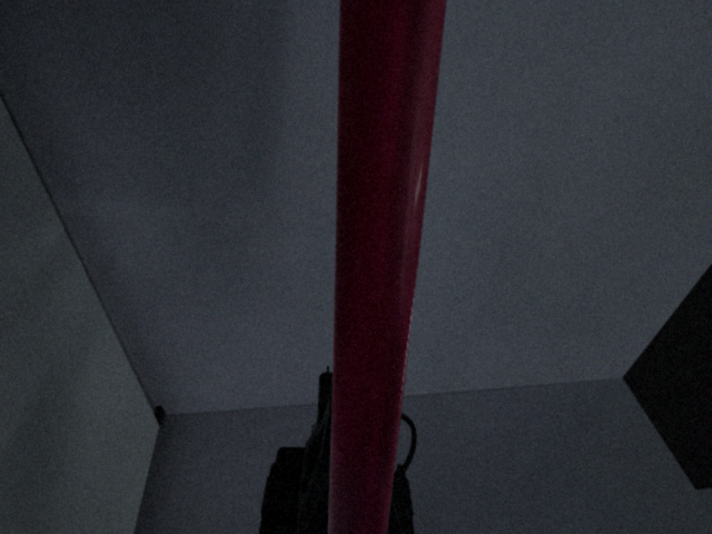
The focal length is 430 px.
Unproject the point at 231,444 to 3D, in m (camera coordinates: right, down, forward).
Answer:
(-0.229, 0.327, 0.801)

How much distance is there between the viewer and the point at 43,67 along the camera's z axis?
0.416m

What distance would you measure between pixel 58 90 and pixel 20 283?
193 millimetres

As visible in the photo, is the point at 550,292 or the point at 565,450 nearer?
the point at 550,292

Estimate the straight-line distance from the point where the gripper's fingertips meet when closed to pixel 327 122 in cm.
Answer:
44.9

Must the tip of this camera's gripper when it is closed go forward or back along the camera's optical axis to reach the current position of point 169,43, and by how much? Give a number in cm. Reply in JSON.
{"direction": "forward", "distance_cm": 32.3}

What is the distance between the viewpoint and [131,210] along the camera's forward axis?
0.530m

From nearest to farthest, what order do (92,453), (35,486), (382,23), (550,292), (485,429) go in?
(382,23) → (35,486) → (92,453) → (550,292) → (485,429)

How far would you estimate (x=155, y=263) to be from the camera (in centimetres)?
58.7

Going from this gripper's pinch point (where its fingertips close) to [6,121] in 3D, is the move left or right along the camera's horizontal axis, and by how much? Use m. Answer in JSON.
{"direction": "left", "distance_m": 0.327}

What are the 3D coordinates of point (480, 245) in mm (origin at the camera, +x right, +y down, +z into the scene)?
(182, -32, 636)

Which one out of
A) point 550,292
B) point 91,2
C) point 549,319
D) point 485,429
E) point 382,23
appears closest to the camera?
point 382,23

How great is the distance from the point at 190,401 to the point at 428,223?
0.559m

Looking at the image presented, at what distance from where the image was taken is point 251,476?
76.1cm

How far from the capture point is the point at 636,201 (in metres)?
0.617

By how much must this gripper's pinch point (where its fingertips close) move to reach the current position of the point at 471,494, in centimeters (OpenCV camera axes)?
(20.1, 34.3, 66.2)

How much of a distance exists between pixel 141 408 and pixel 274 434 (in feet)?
0.789

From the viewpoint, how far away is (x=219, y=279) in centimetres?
62.1

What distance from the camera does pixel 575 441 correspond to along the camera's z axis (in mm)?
834

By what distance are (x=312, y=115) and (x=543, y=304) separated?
51.1 cm

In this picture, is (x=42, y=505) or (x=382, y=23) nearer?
(x=382, y=23)

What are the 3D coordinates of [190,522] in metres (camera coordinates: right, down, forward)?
(-0.268, 0.414, 0.704)

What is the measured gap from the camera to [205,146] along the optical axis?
0.487 m

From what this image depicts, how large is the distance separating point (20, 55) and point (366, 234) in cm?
53.0

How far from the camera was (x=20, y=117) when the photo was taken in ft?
1.453

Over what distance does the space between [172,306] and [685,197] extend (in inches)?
29.98

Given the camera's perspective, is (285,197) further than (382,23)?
Yes
